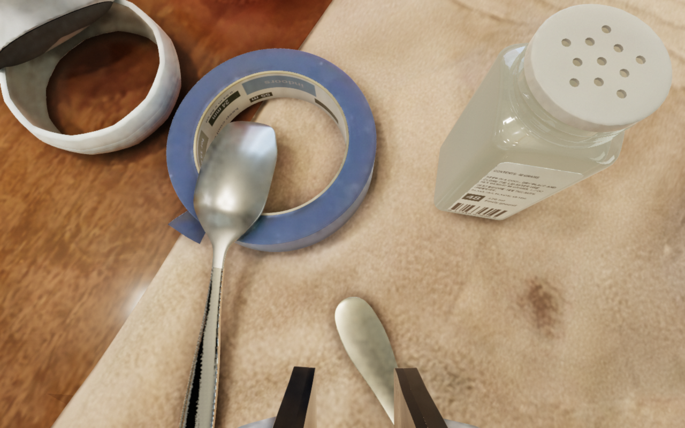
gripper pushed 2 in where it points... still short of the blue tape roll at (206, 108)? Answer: yes
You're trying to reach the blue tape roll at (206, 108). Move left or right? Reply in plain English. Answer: To line up with the blue tape roll at (206, 108), the gripper must shift left.
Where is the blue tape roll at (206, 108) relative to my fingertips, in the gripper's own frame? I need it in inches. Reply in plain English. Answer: The hand-frame displacement from the fingertips to the blue tape roll at (206, 108) is 3.0 in to the left, 4.4 in up and 3.0 in forward.
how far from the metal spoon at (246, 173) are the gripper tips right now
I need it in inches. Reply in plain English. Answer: The metal spoon at (246, 173) sits 4.2 in from the gripper's fingertips.
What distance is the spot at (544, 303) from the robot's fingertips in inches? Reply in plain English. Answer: The straight-line distance between the gripper tips and the spot at (544, 303) is 4.9 in.
